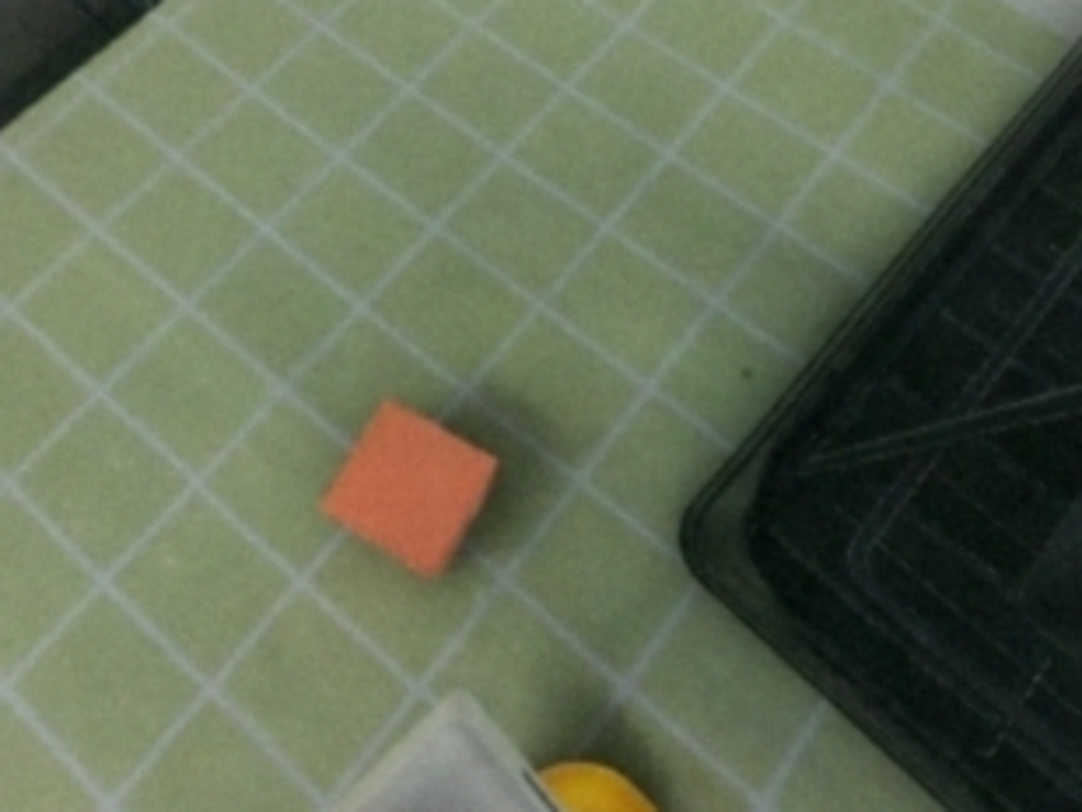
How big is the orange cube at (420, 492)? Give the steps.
Real size ≈ 3.6 cm
Opposite edges: (351, 451), (469, 521)
Apparent size = √((469 − 351)² + (521 − 451)²) = 137 px
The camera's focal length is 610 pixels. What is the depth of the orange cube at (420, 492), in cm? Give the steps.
Depth = focal length × real size / apparent size = 610 × 3.6 / 137 = 16.0 cm
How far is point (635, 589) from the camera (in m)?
0.187
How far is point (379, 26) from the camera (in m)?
0.246
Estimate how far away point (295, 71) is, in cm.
24.0
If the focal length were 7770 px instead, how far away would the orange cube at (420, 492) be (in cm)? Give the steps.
Depth = focal length × real size / apparent size = 7770 × 3.6 / 137 = 204.2 cm
